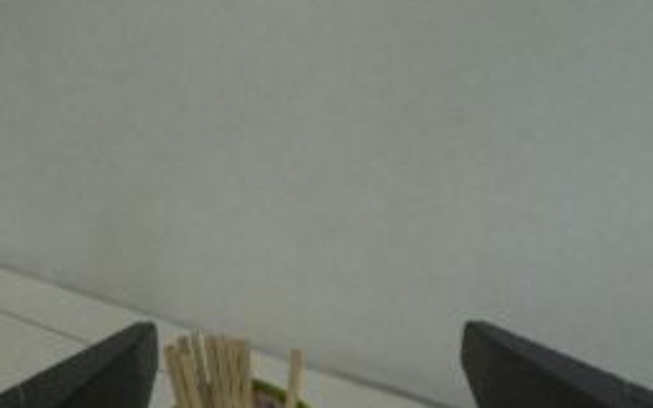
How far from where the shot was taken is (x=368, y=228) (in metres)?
0.525

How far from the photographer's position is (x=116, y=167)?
614mm

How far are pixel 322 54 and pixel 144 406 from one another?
0.444 m

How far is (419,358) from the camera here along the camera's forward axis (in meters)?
0.545

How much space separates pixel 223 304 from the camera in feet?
2.015

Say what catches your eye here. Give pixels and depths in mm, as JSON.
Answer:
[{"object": "chopstick", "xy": [192, 383], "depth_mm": 262}]

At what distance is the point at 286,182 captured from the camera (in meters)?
0.542

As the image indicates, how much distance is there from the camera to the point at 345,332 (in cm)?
56.6

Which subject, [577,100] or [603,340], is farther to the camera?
[603,340]

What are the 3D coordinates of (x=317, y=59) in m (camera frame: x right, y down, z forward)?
(-0.012, -0.142, 0.498)

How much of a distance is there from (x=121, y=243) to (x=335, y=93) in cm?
36.2

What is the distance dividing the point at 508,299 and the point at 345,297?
0.553ft

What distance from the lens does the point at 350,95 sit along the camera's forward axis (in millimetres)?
496

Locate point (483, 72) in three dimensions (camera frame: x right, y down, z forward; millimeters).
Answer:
(135, -115, 454)

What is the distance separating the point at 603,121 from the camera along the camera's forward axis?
436 mm

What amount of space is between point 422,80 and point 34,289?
0.605m
